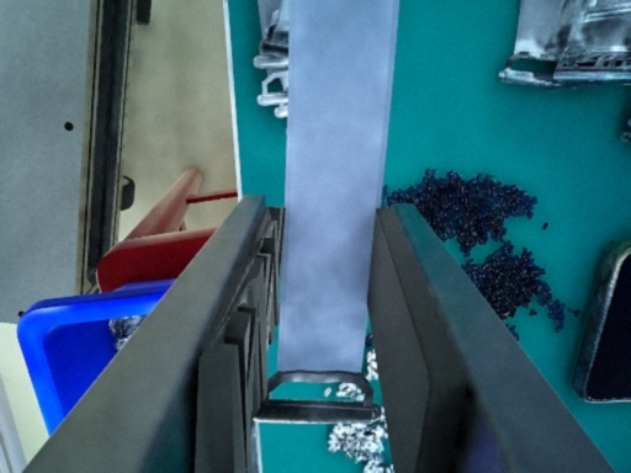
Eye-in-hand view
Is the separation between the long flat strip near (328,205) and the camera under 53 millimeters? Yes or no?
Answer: No.
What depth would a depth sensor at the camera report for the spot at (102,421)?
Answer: 31 millimeters.
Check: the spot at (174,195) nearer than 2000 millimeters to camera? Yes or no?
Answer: Yes.
